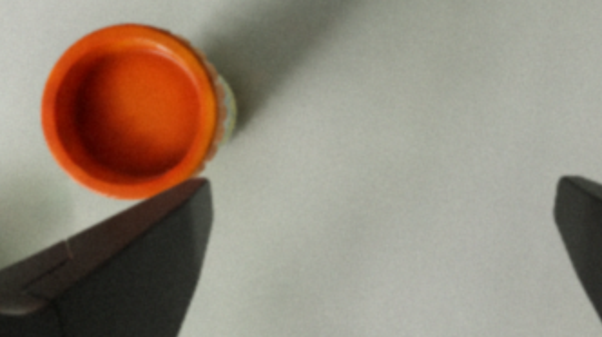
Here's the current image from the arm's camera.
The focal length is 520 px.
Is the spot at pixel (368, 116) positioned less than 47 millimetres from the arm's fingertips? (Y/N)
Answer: N
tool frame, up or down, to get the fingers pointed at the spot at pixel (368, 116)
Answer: down
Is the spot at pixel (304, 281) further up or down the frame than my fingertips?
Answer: down
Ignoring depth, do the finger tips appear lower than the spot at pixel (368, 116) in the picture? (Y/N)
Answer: Y
